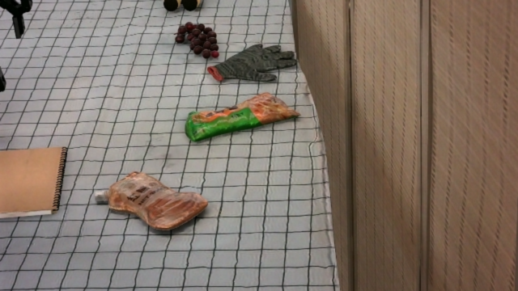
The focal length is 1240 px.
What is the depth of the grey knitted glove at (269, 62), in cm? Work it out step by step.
Actual span ≈ 14.8 cm
Edges: (223, 61), (296, 63)
Span in pixels = √((296 - 223)² + (63 - 61)²) = 73 px
Depth = focal length × actual span / span in pixels = 1240 × 14.8 / 73 = 251.4 cm
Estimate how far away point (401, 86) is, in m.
2.15
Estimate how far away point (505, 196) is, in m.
1.77
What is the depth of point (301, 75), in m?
2.45
